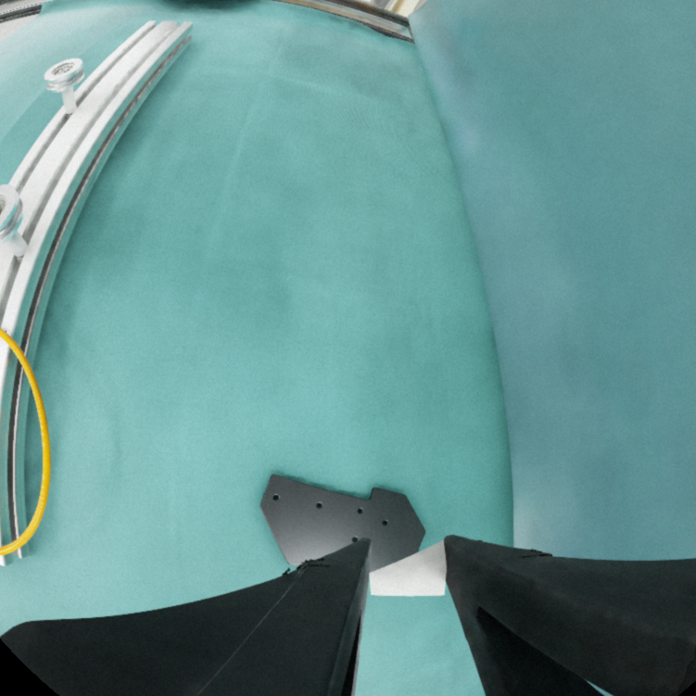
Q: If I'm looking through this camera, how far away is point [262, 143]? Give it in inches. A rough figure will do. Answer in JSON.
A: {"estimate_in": 9}
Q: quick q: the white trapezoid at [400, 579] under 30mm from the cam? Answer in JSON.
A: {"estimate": false}
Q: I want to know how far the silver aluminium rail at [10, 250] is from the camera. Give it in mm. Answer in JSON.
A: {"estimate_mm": 121}
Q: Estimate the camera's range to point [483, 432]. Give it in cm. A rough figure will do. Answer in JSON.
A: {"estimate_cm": 23}
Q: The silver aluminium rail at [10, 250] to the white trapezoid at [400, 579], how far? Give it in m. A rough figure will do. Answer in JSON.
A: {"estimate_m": 0.24}
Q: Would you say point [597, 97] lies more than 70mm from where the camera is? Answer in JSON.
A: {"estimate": true}
